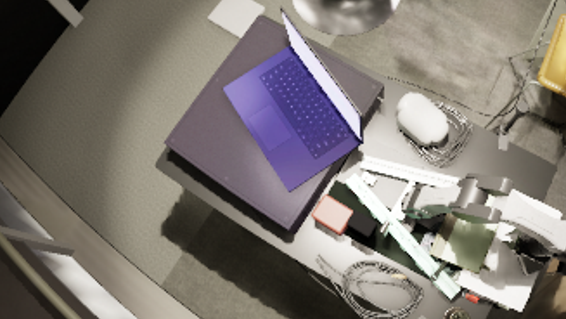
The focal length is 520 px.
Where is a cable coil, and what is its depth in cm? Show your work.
Pixel: (343, 285)
Edge pixels: (349, 305), (382, 261)
Apparent span = √((382 - 349)² + (305 - 261)²) = 55 px
Real span ≈ 14.9 cm
Distance from the camera = focal length · real span / apparent span = 520 · 14.9 / 55 = 140.9 cm
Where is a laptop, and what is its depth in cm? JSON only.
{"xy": [317, 122], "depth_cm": 138.7}
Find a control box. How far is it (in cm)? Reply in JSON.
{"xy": [199, 139], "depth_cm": 139.1}
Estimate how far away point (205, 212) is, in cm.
239.1
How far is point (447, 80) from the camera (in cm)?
260.4
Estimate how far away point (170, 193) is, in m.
2.432
